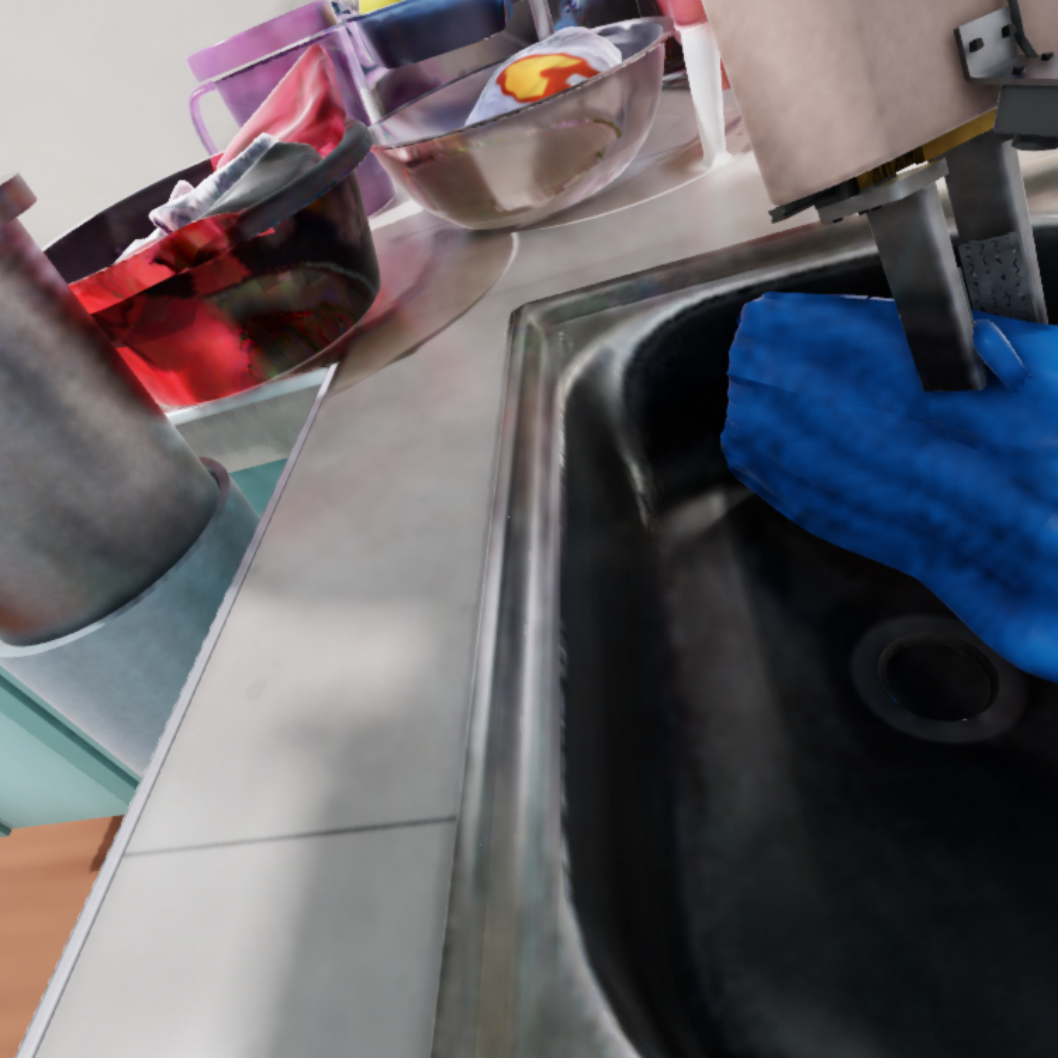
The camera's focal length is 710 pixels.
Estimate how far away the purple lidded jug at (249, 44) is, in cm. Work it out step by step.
Actual size ≈ 15.5 cm
Opposite edges: (190, 70), (333, 9)
Size in the image = √((333 - 190)² + (70 - 9)²) = 155 px
Depth = focal length · actual size / size in the image = 710 · 15.5 / 155 = 71.0 cm
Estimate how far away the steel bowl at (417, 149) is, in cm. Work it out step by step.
Actual size ≈ 23.6 cm
Opposite edges: (399, 187), (662, 81)
Size in the image = √((662 - 399)² + (187 - 81)²) = 284 px
Depth = focal length · actual size / size in the image = 710 · 23.6 / 284 = 59.0 cm
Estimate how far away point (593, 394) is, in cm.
45.8
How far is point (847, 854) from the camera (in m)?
0.305
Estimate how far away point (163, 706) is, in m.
0.436
